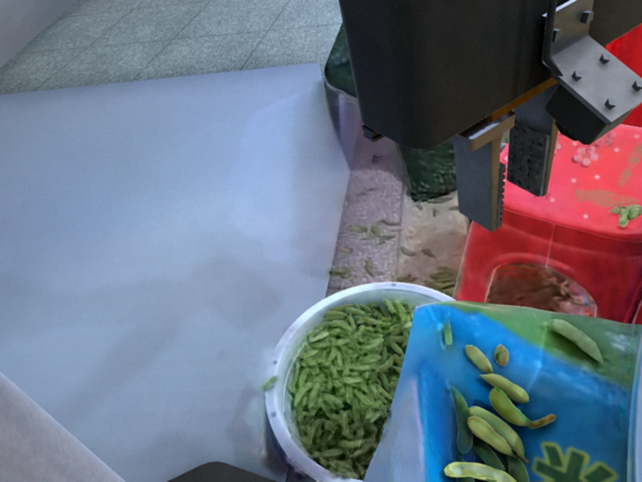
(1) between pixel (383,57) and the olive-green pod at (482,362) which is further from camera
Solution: olive-green pod at (482,362)
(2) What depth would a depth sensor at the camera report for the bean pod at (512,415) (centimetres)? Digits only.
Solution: 35.7
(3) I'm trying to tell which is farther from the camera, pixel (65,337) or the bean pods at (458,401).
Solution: pixel (65,337)
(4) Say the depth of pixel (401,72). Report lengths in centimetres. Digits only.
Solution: 16.9
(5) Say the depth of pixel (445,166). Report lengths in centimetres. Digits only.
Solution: 148.7
